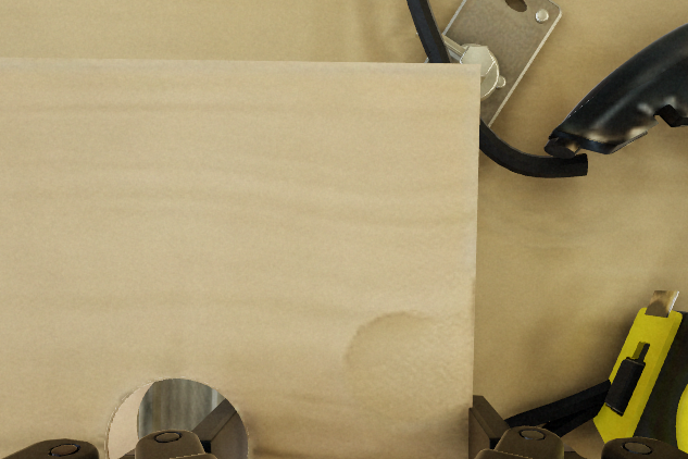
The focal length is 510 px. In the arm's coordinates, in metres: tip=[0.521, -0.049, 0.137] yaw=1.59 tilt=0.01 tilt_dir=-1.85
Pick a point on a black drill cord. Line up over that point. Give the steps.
Black drill cord: at (516, 164)
Going straight down, the gripper lands at: (359, 382)
Offset right in the picture ≈ 0.054 m
Offset up in the picture ≈ 0.082 m
Picture right, in the arm's axes = (cos(yaw), sin(yaw)) = (cos(1.59), sin(1.59)) = (-0.019, 1.000)
Picture up, in the arm's axes = (-sin(yaw), cos(yaw)) = (-1.000, -0.019)
Move = offset right * picture right + offset up * picture up = 0.054 * (-0.019, 1.000) + 0.082 * (-1.000, -0.019) = (-0.083, 0.052) m
New position = tip + move = (0.521, -0.049) + (-0.083, 0.052) = (0.438, 0.003) m
Distance to move = sqrt((-0.083)^2 + 0.052^2) = 0.098 m
Lined up before the move (within 0.02 m)? 0.098 >= 0.02, so no
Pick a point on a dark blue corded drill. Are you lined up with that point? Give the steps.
Dark blue corded drill: at (645, 91)
Going straight down, the gripper lands at: (359, 382)
Offset right in the picture ≈ 0.088 m
Offset up in the picture ≈ 0.101 m
Picture right, in the arm's axes = (cos(yaw), sin(yaw)) = (cos(1.59), sin(1.59)) = (-0.019, 1.000)
Picture up, in the arm's axes = (-sin(yaw), cos(yaw)) = (-1.000, -0.019)
Move = offset right * picture right + offset up * picture up = 0.088 * (-0.019, 1.000) + 0.101 * (-1.000, -0.019) = (-0.103, 0.086) m
New position = tip + move = (0.521, -0.049) + (-0.103, 0.086) = (0.418, 0.037) m
Distance to move = sqrt((-0.103)^2 + 0.086^2) = 0.134 m
Lined up (within 0.02 m)? 0.134 >= 0.02, so no
